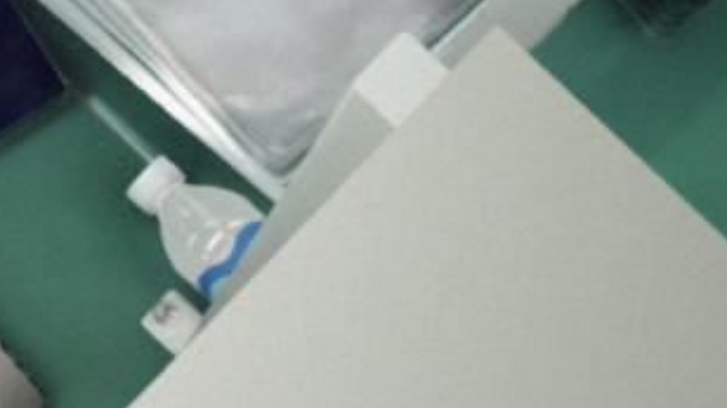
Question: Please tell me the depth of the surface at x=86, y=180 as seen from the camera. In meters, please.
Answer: 1.62 meters

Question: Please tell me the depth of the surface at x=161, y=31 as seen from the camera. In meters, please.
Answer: 1.57 meters

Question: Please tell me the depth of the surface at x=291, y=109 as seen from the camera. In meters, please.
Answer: 1.57 meters

